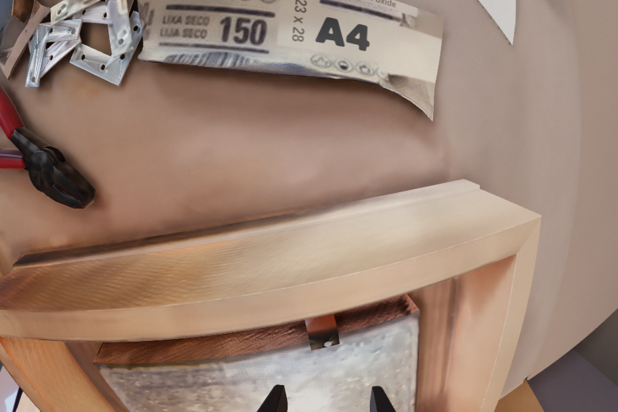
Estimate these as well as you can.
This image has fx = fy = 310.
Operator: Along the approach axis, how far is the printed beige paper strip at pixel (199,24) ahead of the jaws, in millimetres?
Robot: 84 millimetres in the pointing direction.
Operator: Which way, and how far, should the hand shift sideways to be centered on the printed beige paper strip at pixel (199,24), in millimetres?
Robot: Estimate: 67 millimetres to the left.
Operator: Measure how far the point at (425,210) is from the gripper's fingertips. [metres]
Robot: That's about 0.101 metres.
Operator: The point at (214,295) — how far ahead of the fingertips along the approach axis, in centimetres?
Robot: I'd say 1.8 centimetres.
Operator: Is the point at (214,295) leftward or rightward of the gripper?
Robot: The answer is left.
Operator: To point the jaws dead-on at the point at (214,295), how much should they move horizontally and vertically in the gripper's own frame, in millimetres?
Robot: It's 41 millimetres to the left and 33 millimetres up.
